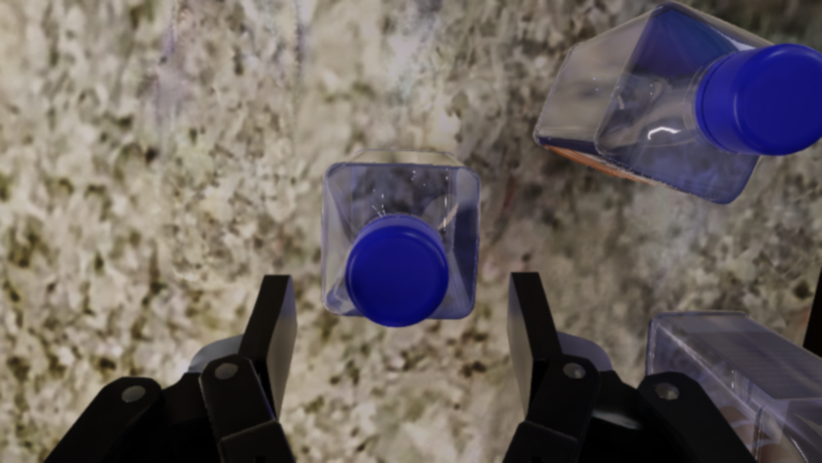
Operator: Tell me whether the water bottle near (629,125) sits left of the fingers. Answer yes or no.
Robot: no
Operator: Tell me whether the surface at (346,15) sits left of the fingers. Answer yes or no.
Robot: yes
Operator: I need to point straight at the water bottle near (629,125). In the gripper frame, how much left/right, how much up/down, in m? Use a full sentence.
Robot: The gripper should go 0.078 meters to the right and 0.030 meters up.
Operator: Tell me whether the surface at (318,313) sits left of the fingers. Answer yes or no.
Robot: yes
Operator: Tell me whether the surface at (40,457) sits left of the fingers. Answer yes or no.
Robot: yes
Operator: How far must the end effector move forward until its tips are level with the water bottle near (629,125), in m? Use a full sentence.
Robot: The fingertips would come level with the water bottle near (629,125) after a forward move of 0.053 meters.
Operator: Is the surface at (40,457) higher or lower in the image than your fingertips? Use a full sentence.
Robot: In the image, the surface at (40,457) appears lower than the fingertips.
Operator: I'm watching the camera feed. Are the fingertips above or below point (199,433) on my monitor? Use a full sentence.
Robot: In the 2D image, the fingertips are above point (199,433).
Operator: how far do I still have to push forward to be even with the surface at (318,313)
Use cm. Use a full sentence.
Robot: The approach depth from the fingertips to the surface at (318,313) is about 14.7 centimeters.
